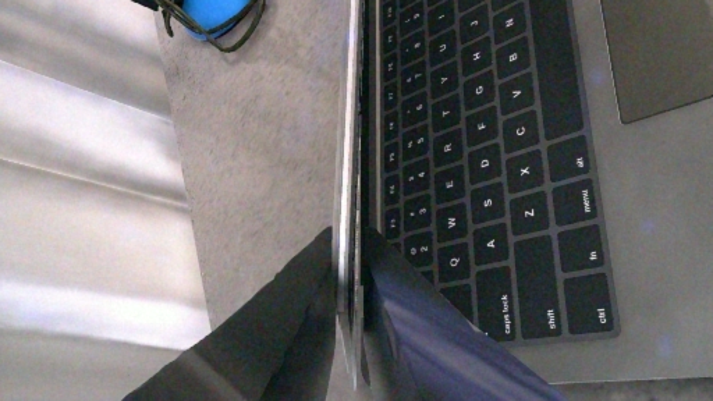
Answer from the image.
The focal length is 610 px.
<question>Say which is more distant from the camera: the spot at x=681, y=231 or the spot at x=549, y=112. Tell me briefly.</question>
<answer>The spot at x=549, y=112 sits farther back.</answer>
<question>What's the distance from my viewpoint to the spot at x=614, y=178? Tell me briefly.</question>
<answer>The camera is 21.6cm from the spot at x=614, y=178.</answer>
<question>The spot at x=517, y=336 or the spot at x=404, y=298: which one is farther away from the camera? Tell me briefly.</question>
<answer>It's the spot at x=517, y=336.</answer>
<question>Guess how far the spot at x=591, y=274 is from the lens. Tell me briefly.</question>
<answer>Around 21.4cm.</answer>
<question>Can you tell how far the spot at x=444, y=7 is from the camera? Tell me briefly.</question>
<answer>It's about 29.9cm away.</answer>
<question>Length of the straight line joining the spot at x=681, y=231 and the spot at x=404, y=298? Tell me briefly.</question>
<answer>approx 15.2cm</answer>
